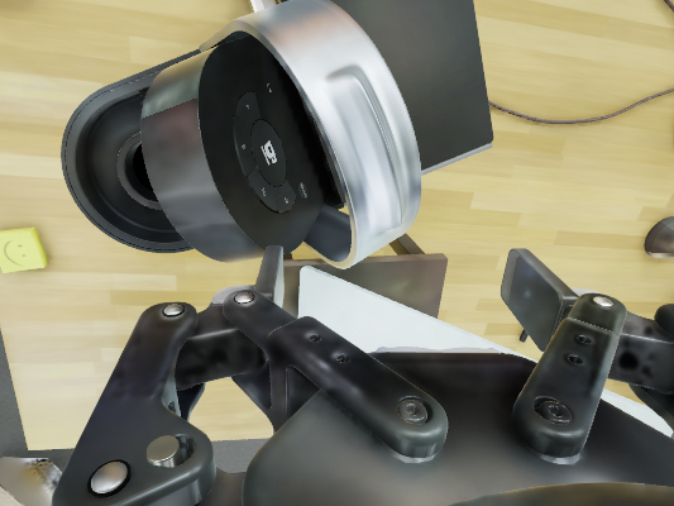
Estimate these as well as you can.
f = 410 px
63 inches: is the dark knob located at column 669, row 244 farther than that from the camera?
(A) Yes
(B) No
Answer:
B
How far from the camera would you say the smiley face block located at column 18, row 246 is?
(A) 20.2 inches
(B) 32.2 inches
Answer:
A
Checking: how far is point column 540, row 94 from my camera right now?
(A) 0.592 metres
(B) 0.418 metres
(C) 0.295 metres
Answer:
A
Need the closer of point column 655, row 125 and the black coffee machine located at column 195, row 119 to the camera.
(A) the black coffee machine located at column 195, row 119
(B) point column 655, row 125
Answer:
A
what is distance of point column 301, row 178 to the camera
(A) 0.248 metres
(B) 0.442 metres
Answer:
A
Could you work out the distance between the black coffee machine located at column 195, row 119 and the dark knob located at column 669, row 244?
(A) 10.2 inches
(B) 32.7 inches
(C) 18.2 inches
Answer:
B
